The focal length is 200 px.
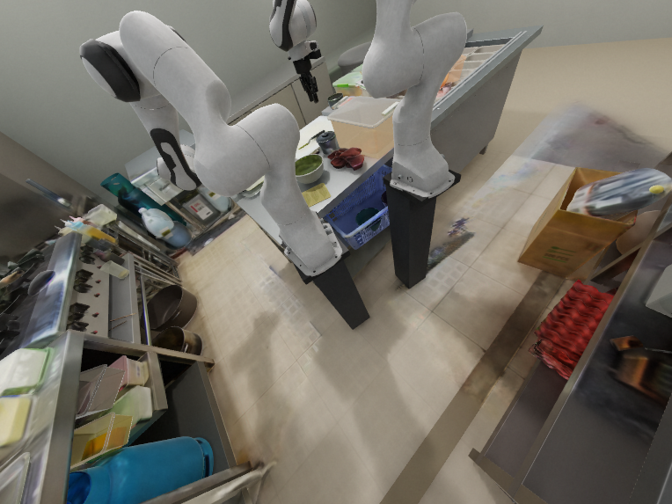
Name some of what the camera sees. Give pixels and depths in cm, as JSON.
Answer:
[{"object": "cardboard box", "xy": [561, 252], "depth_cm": 106.1}, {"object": "white plastic bottle", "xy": [151, 217], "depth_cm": 206.7}]

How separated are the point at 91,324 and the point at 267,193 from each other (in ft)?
4.17

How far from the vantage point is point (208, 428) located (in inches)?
42.17

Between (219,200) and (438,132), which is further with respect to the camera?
(219,200)

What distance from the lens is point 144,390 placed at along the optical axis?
2.979ft

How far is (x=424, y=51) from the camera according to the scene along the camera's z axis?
463mm

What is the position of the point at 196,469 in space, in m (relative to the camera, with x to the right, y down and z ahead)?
(-0.607, 0.944, 0.885)

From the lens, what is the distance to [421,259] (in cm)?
115.8

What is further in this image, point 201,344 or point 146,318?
point 201,344

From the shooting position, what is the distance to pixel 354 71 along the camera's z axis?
52.94 inches

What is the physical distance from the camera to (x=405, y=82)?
0.50m

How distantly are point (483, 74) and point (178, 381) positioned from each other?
97.94 inches

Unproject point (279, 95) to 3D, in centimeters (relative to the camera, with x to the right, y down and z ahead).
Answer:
(-62.8, -171.5, 223.6)

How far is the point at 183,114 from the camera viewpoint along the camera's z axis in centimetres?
41.1

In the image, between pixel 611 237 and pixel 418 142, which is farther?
pixel 611 237

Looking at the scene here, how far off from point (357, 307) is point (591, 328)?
0.93 metres

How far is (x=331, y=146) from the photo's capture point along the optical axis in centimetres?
102.0

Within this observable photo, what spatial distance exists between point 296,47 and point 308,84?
5.09 inches
